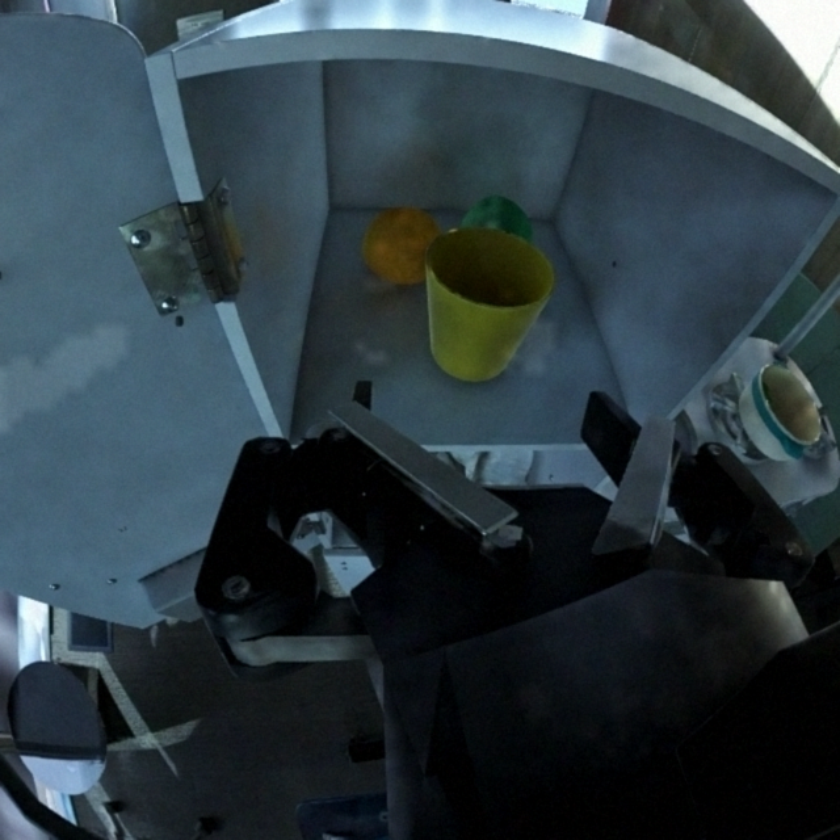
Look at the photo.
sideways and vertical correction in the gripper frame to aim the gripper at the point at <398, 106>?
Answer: 3.3 centimeters to the left, then 17.0 centimeters up.
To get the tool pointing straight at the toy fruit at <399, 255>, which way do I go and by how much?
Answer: 3.3 centimeters to the left, then 3.9 centimeters up.
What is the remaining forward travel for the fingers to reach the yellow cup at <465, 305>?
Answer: Around 6.3 centimeters.
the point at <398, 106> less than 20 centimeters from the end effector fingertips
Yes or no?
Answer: No.
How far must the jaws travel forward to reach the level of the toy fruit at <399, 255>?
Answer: Around 16.1 centimeters.
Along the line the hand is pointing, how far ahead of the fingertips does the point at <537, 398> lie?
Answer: Around 10.4 centimeters.
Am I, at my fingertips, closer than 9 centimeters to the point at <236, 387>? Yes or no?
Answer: No.
